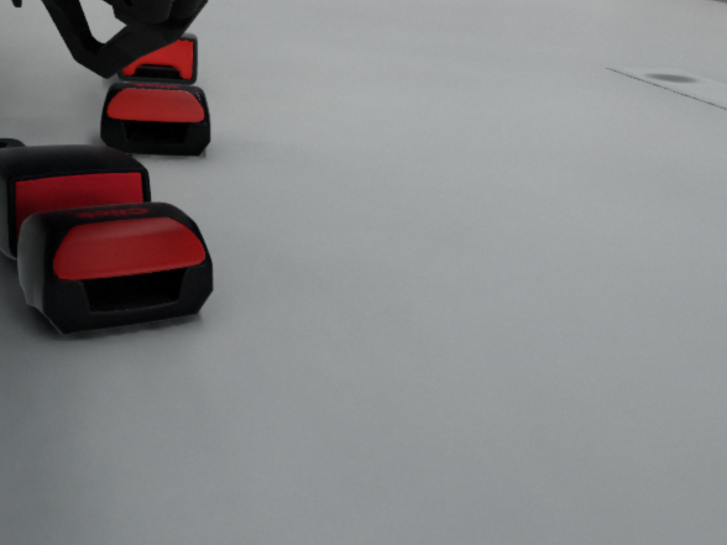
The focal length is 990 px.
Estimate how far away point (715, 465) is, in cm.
25.2
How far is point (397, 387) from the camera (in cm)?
27.7
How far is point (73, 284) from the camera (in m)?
0.281
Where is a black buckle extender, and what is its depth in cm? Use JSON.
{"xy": [166, 261], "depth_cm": 29.4}
